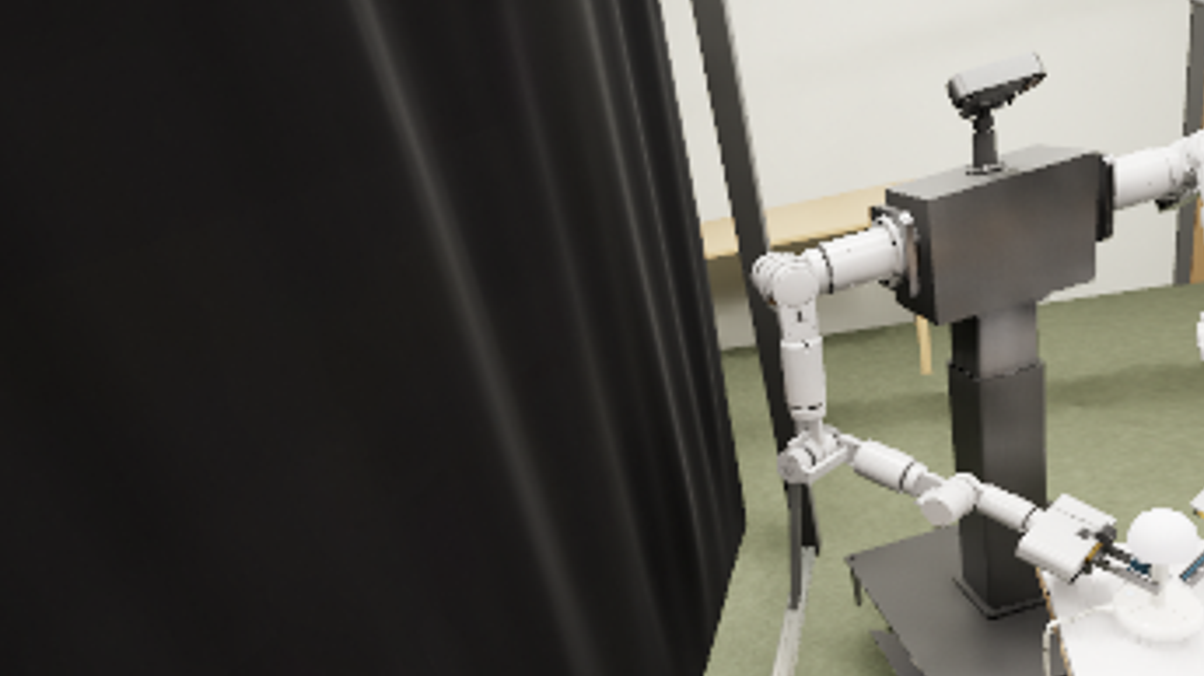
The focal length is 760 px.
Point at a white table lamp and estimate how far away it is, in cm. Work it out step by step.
Position in the image: (1156, 534)
Opposite edges: (1145, 636), (1185, 518)
Apparent span = √((1185 - 1145)² + (636 - 518)²) = 125 px
Real span ≈ 19.6 cm
Distance from the camera = focal length × real span / apparent span = 760 × 19.6 / 125 = 119.2 cm
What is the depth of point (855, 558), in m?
2.035
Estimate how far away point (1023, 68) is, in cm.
125.1
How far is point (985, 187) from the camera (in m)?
1.303
